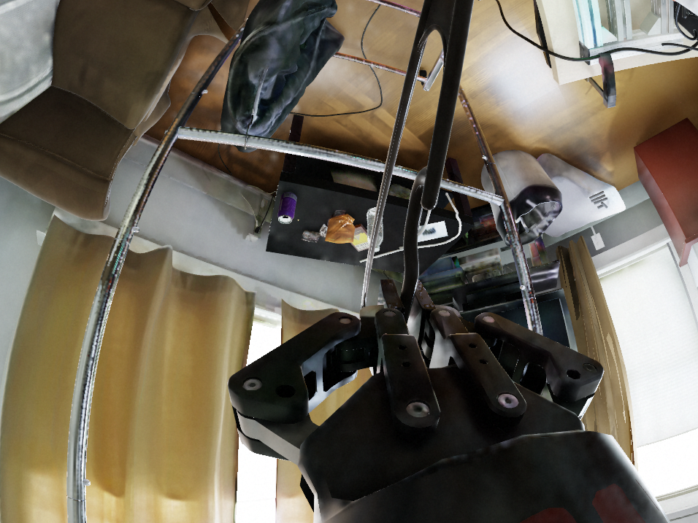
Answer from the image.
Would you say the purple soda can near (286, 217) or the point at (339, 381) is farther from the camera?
The purple soda can near (286, 217)

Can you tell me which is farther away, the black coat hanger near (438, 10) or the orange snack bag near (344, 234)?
The orange snack bag

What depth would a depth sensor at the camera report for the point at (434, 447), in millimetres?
66 mm

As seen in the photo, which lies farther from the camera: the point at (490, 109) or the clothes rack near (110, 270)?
The point at (490, 109)

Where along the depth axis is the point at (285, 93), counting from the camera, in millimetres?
730 mm

